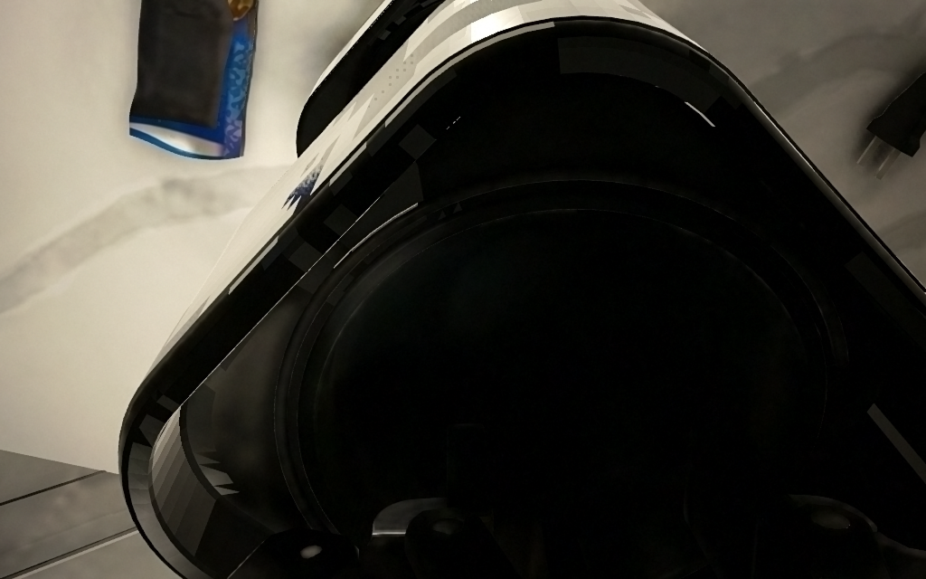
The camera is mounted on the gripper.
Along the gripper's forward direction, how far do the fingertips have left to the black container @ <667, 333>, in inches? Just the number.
2.1
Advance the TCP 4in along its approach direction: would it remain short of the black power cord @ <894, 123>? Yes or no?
yes
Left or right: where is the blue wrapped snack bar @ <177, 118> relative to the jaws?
left
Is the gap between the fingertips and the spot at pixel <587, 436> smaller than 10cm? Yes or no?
yes
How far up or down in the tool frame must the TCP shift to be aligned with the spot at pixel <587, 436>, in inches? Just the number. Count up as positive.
-0.8
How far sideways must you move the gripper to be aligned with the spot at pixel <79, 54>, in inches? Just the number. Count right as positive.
-7.3
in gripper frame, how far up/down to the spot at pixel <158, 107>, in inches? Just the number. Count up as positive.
2.5
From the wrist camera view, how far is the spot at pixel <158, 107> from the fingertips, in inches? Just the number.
11.0
